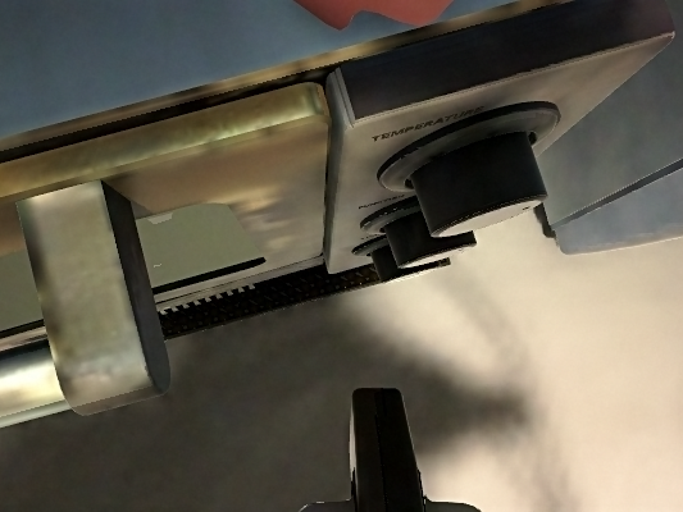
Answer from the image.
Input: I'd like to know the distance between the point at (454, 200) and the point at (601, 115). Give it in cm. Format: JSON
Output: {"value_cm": 17.0}
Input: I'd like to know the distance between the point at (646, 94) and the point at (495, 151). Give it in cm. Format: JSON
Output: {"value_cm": 14.1}
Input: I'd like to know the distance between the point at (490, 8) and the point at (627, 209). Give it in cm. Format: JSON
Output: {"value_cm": 18.5}
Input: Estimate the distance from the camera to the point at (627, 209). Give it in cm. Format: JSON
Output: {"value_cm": 25.1}
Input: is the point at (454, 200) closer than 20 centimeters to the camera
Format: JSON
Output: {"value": true}
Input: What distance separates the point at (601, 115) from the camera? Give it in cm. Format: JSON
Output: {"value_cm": 25.2}
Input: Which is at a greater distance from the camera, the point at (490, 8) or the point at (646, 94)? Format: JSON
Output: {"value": "point at (646, 94)"}
